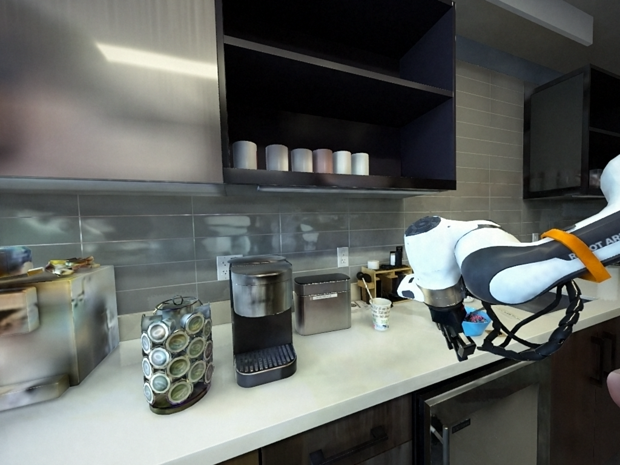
<question>nearer the camera? the paper cup seen at 381,311 or the coffee machine seen at 273,297</question>
<answer>the coffee machine</answer>
<question>Distance of the steel bin seen at 318,310 from the lens?</question>
<answer>34.7 inches</answer>
<question>What's the range from the camera to the surface at 382,179?</question>
<answer>34.1 inches</answer>
<question>Need depth of the surface at 434,315 from the camera.</question>
<answer>18.7 inches</answer>
<question>Estimate depth: the surface at 201,415.</question>
<answer>20.5 inches</answer>
<question>please estimate depth for the surface at 309,139</question>
<answer>43.5 inches</answer>
<question>From the surface at 201,415, how far is the coffee machine seen at 273,297?</question>
<answer>12.5 inches</answer>
